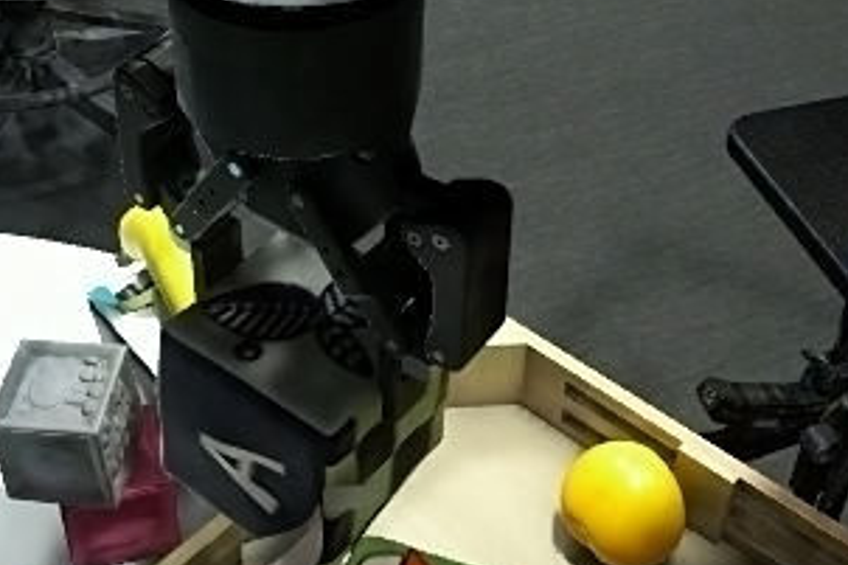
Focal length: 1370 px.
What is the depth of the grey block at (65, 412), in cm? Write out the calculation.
Physical size ≈ 7.6 cm
Opposite edges: (59, 503), (70, 340)
Size in pixels = √((70 - 59)² + (503 - 340)²) = 163 px
Distance = focal length × physical size / size in pixels = 1370 × 7.6 / 163 = 63.9 cm
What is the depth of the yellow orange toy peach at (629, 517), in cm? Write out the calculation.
Physical size ≈ 6.0 cm
Opposite edges: (594, 447), (652, 564)
Size in pixels = √((652 - 594)² + (564 - 447)²) = 131 px
Distance = focal length × physical size / size in pixels = 1370 × 6.0 / 131 = 62.7 cm
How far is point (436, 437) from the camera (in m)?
0.52
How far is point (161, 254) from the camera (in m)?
0.70
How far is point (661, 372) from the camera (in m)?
1.76
